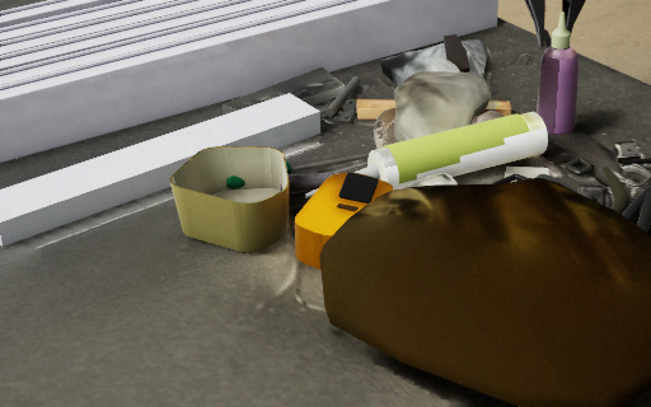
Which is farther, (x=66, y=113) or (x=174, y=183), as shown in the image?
(x=66, y=113)

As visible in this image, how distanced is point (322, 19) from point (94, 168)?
0.398 metres

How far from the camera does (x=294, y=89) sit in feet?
5.997

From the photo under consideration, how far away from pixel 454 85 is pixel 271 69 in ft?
0.836

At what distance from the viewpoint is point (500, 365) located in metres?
1.241

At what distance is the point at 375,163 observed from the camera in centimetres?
160.1

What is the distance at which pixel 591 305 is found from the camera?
4.238 ft

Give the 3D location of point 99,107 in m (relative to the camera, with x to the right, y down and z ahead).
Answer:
(-0.271, -0.115, 1.743)

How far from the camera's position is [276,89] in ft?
6.000

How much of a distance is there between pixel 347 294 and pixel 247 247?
0.213 metres

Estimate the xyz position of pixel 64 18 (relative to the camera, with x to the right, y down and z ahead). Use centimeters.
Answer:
(-33.9, -24.0, 188.3)

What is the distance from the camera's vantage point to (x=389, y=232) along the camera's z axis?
54.91 inches

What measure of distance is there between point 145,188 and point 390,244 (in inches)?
14.55

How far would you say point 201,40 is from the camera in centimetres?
181.6

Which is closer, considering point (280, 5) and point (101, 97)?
point (101, 97)

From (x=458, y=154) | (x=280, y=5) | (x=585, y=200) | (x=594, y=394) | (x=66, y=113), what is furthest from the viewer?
(x=280, y=5)

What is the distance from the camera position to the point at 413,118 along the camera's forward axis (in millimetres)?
1678
